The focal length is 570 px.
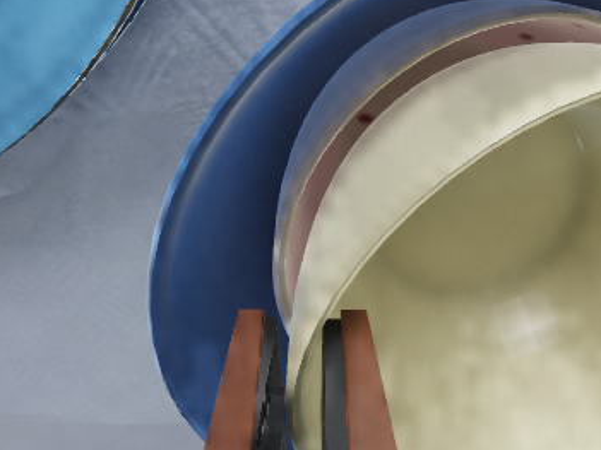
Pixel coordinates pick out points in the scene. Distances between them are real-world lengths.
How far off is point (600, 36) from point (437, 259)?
7.6 cm

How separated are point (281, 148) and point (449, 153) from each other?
0.312 feet

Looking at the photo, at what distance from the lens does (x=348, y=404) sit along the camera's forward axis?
0.249ft

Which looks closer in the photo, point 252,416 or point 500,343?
point 252,416

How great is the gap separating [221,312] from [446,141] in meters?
0.08

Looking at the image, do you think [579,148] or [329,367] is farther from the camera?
[579,148]

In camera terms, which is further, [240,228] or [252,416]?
[240,228]

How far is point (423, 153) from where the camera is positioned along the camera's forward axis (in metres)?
0.07

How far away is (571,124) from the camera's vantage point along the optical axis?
13.7 cm

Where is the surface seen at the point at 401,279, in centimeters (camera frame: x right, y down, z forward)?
(2.9, 1.6, 16.0)

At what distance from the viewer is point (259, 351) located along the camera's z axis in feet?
0.28

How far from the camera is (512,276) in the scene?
165 millimetres

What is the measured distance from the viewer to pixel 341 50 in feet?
0.49

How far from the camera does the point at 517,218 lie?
15.3 cm

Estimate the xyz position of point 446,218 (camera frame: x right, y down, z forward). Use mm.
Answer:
(40, -2, 150)

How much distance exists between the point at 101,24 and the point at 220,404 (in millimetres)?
90

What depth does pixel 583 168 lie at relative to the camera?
14.6cm
